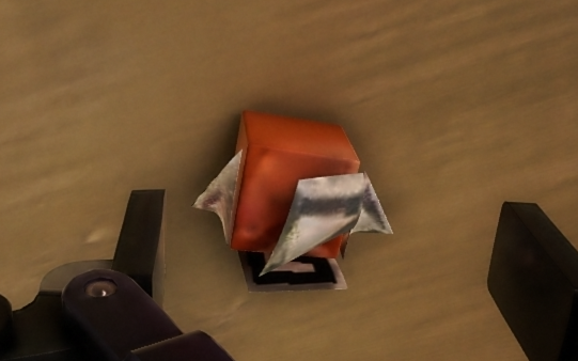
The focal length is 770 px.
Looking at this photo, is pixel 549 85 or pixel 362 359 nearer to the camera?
pixel 549 85

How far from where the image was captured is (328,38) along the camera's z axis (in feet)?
0.676

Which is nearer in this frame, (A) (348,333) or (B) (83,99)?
(B) (83,99)

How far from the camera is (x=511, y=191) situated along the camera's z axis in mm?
230

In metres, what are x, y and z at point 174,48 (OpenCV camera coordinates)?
(-0.030, -0.035, 0.202)

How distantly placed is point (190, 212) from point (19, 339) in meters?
0.110

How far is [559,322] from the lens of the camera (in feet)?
0.450

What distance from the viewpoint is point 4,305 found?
0.359 feet

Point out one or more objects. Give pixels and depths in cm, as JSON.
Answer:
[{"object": "small red box", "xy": [301, 167], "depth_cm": 18.9}]

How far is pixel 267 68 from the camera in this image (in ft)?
0.680

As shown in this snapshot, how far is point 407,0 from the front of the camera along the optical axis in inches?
8.06

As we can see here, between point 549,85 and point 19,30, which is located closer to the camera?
point 19,30

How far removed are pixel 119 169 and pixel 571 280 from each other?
12.5 centimetres

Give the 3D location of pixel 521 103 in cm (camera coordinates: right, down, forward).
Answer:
(6.4, -2.1, 21.9)

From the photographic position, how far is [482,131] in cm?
22.1

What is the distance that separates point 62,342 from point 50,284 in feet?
0.052

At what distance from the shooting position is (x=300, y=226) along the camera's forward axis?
0.601 ft

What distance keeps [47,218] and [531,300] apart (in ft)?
0.439
